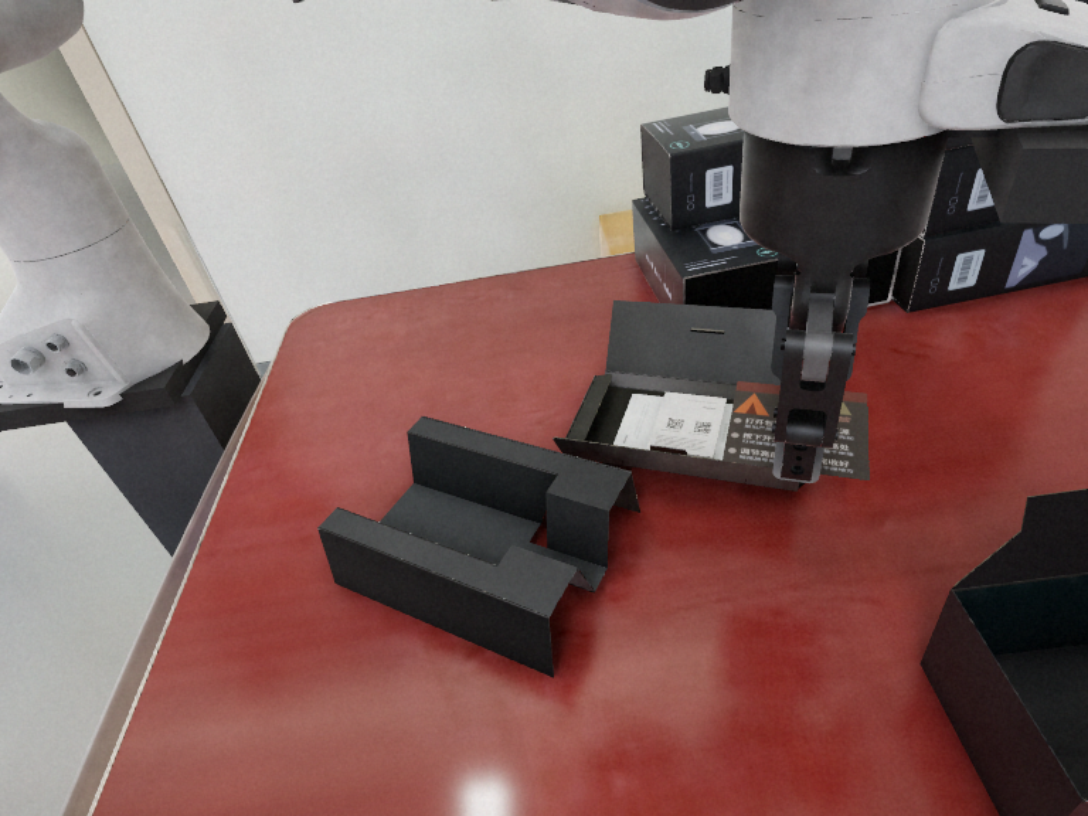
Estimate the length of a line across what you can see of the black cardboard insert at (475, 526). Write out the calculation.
True size ≈ 13.7 cm
Edges: (433, 625), (513, 440)
Size in the image = √((513 − 433)² + (625 − 440)²) = 202 px
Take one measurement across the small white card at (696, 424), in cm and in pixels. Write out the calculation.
True size ≈ 4.9 cm
Edges: (657, 419), (719, 428)
Size in the image = √((719 − 657)² + (428 − 419)²) = 63 px
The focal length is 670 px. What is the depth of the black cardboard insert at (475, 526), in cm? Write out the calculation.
Depth = focal length × true size / size in the image = 670 × 13.7 / 202 = 45.4 cm
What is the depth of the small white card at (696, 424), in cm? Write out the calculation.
Depth = focal length × true size / size in the image = 670 × 4.9 / 63 = 52.1 cm
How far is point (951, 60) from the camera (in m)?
0.210
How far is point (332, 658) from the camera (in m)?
0.431
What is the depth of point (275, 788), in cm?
37.3
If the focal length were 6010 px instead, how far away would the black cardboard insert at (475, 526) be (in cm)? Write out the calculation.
Depth = focal length × true size / size in the image = 6010 × 13.7 / 202 = 407.6 cm
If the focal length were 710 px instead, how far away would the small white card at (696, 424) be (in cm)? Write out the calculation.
Depth = focal length × true size / size in the image = 710 × 4.9 / 63 = 55.2 cm
